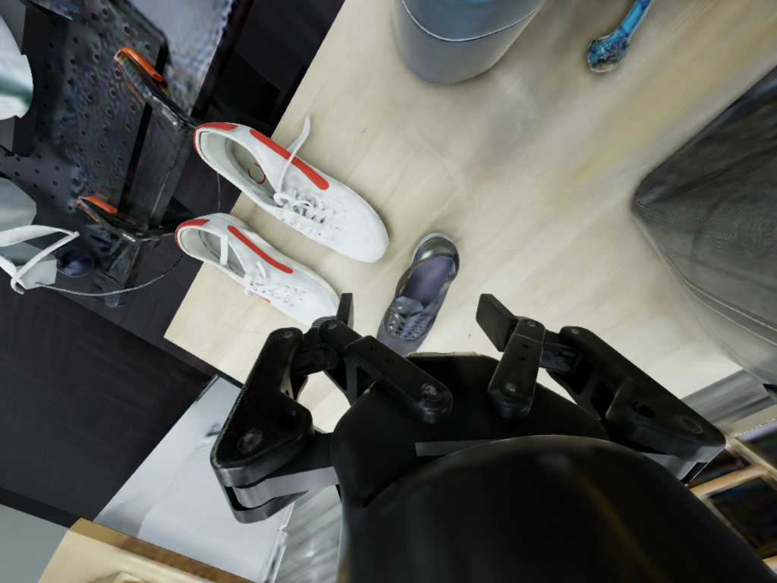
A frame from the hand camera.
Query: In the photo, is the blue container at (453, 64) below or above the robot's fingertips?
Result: Above
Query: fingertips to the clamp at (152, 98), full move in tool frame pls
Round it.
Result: Left 28cm, up 16cm and forward 21cm
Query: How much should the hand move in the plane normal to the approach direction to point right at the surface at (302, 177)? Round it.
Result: Left 11cm and up 8cm
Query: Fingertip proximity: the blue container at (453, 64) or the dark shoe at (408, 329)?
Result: The dark shoe
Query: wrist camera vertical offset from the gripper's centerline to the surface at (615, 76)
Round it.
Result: Up 18cm
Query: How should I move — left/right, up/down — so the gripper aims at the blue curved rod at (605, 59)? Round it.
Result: Right 22cm and up 19cm
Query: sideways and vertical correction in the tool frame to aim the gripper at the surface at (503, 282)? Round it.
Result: Right 17cm and down 7cm
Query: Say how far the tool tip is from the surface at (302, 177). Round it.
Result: 21cm
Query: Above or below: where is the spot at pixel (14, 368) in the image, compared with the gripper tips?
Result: Below
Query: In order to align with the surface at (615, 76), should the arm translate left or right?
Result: Right
